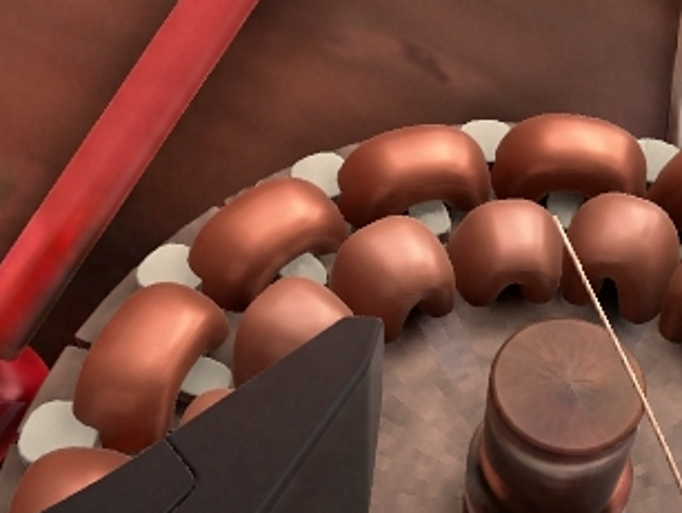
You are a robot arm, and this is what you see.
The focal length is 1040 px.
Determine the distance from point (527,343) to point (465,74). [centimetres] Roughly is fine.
8 cm
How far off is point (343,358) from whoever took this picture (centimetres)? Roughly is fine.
9 cm
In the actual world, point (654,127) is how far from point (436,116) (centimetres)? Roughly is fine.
4 cm
